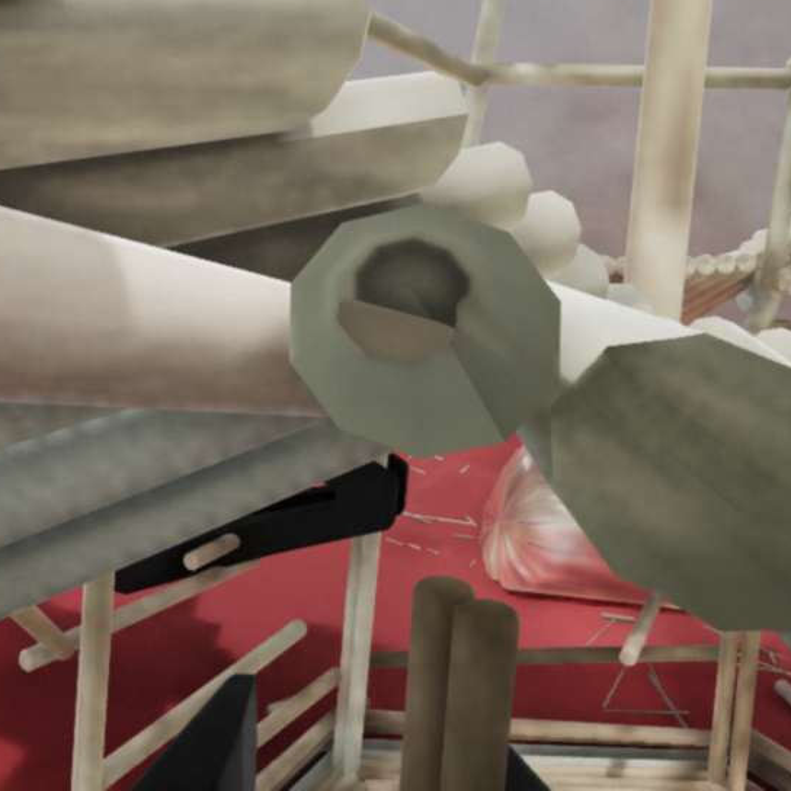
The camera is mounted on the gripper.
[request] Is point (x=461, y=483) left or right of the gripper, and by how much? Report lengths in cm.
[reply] Roughly 5.8 cm right.
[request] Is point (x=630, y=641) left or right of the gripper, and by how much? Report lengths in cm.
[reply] Roughly 8.0 cm right.
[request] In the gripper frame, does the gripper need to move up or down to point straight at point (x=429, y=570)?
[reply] You'd move down.
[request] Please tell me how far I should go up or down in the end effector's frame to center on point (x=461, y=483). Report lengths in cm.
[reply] You'd move 11.6 cm down.
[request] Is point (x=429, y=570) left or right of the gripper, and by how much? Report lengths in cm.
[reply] Roughly 3.7 cm right.
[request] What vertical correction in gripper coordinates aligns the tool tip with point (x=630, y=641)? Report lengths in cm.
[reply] Shift 7.6 cm down.
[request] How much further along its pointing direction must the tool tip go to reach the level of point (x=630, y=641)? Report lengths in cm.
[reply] About 11.7 cm, forward only.
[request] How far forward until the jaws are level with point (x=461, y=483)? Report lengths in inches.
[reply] 11.4 in.
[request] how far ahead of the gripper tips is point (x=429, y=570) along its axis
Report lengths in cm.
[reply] Around 22.4 cm to go.
